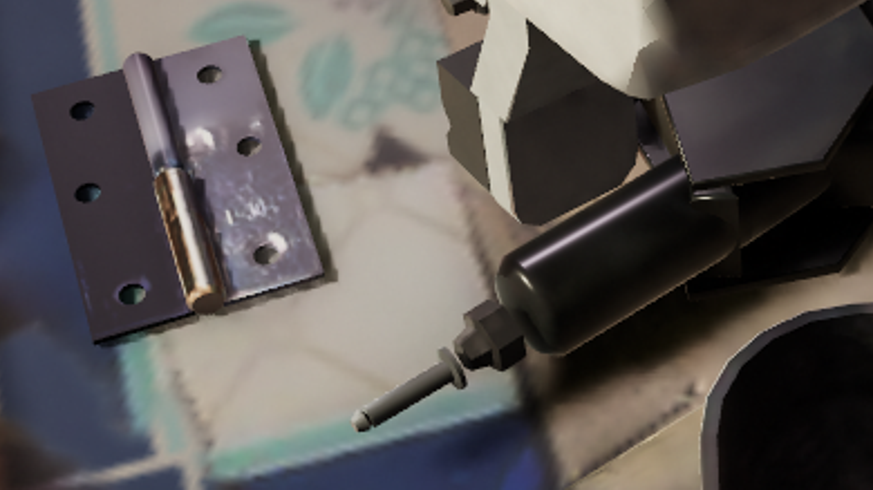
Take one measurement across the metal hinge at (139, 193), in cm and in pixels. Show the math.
True span ≈ 4.3 cm
Opposite edges: (60, 219), (281, 148)
Span in pixels = √((281 - 60)² + (219 - 148)²) = 232 px
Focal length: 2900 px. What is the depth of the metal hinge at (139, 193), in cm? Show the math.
Depth = focal length · true span / span in pixels = 2900 · 4.3 / 232 = 53.8 cm
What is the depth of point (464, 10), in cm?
54.8
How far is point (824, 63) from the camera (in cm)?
51.0
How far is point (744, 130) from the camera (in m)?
0.501
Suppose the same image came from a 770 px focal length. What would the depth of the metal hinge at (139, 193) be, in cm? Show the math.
Depth = focal length · true span / span in pixels = 770 · 4.3 / 232 = 14.3 cm
